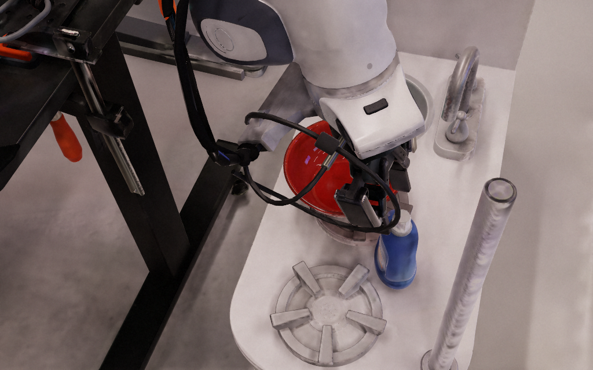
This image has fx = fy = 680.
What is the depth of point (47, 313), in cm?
133.8
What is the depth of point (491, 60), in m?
1.06
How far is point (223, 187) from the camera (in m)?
1.39
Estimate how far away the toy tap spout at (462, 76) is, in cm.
86.3
